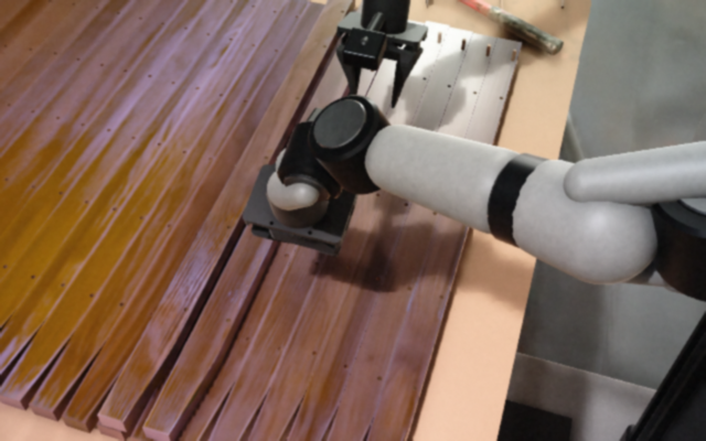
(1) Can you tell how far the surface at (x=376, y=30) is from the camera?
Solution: 932 mm
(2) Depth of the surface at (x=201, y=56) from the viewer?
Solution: 1257 mm
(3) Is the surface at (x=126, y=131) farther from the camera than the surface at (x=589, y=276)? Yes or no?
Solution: Yes
